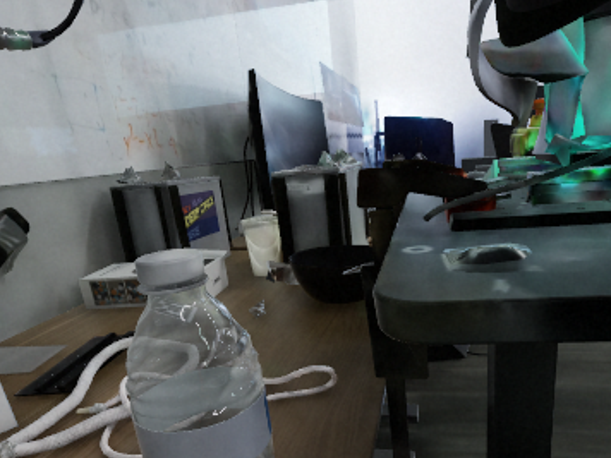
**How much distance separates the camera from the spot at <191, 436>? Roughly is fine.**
8 in.

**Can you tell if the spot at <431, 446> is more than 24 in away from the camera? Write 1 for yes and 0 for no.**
1

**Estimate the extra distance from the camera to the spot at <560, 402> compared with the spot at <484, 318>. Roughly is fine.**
I'd say 45 in.

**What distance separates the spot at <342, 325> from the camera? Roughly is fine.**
It's roughly 25 in from the lens.

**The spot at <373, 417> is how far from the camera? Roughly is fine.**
It's 16 in away.

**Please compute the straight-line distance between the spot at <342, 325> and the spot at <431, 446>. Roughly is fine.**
32 in

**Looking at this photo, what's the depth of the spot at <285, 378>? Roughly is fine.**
Approximately 18 in.

